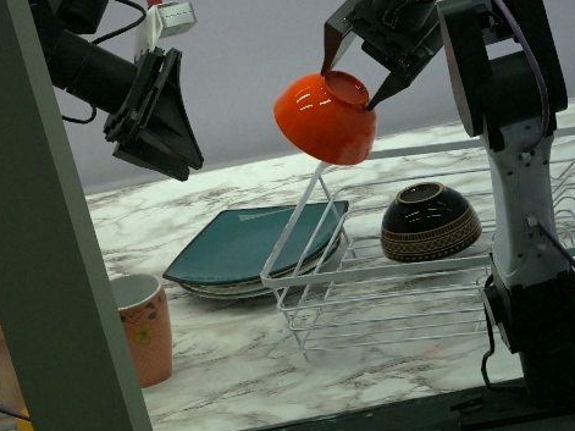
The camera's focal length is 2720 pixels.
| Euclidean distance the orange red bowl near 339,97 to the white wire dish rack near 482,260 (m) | 0.23 |
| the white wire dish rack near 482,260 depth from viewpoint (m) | 2.73 |
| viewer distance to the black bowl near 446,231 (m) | 2.94 |
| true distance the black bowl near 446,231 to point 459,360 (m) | 0.20 |
